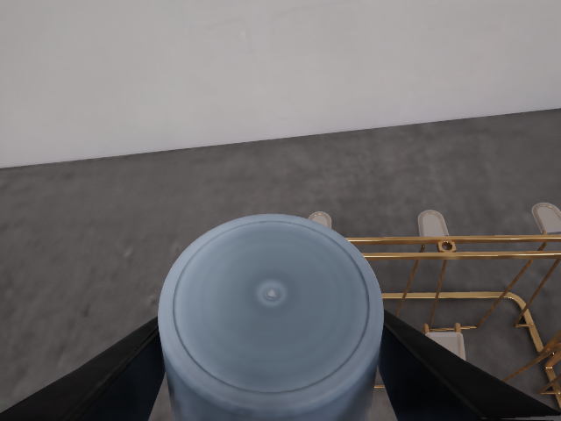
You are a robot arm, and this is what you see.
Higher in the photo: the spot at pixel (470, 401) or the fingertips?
the fingertips
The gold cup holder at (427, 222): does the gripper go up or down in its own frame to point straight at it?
down
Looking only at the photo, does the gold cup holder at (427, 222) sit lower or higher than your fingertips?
higher
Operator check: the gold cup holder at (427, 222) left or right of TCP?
right
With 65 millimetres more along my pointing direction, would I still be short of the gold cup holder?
yes
